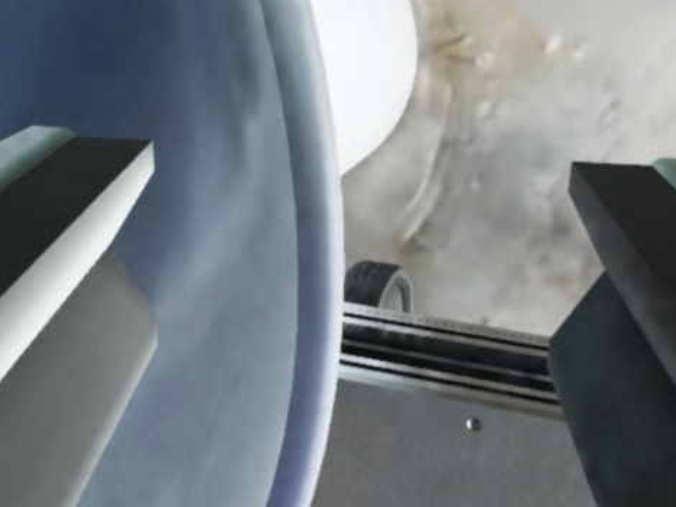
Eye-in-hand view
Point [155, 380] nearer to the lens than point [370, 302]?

yes

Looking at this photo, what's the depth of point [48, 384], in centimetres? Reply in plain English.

Depth: 7.6 cm.

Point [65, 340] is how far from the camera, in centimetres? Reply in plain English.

Depth: 8.2 cm.

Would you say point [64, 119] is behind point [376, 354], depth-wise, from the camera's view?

no

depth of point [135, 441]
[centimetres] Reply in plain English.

Estimated at 19.0 cm.

